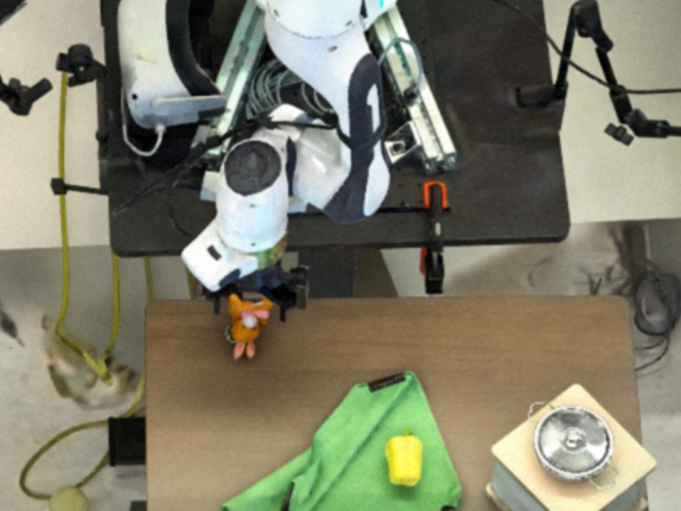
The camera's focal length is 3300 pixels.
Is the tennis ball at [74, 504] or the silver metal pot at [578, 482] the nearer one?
The silver metal pot is closer.

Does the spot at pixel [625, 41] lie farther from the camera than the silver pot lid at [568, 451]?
Yes.

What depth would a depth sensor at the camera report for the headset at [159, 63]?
4.24 m.

